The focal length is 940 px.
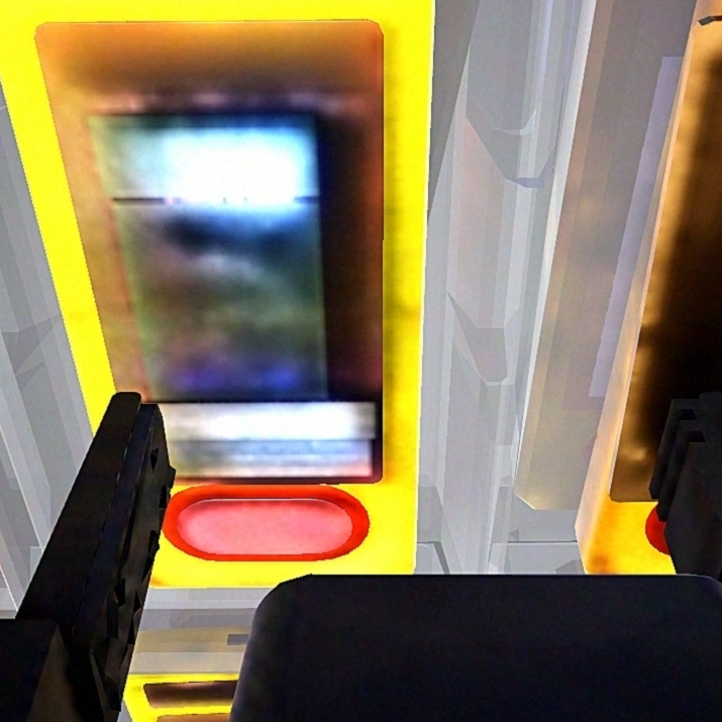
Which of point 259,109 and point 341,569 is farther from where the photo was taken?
point 341,569

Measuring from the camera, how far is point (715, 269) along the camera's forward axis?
140 mm

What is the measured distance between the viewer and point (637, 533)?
0.18 meters

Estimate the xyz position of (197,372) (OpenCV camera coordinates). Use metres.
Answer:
(-0.027, 0.002, 0.155)

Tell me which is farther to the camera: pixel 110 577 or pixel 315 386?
pixel 315 386

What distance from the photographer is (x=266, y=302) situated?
147mm

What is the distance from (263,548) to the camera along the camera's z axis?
0.596 ft

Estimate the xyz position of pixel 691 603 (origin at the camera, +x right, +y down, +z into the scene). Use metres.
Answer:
(0.015, 0.011, 0.042)

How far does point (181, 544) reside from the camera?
182 mm

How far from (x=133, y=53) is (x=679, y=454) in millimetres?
86

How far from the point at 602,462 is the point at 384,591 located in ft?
0.46

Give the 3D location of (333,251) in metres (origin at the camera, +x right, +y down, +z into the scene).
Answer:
(-0.004, -0.016, 0.141)

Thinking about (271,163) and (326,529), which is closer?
(271,163)

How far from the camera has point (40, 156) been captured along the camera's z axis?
13.2 cm

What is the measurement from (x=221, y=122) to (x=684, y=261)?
0.231 feet

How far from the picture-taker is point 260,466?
0.17 m

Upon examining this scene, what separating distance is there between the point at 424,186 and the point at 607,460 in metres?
0.07

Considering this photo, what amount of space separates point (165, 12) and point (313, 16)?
1.9 centimetres

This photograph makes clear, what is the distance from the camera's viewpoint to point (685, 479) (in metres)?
0.11

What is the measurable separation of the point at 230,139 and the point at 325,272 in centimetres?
2.5

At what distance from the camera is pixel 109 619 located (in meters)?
0.10

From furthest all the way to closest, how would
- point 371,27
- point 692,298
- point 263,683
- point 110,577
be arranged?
point 692,298 > point 371,27 > point 110,577 > point 263,683

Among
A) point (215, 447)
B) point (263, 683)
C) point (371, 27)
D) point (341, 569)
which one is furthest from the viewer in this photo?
point (341, 569)
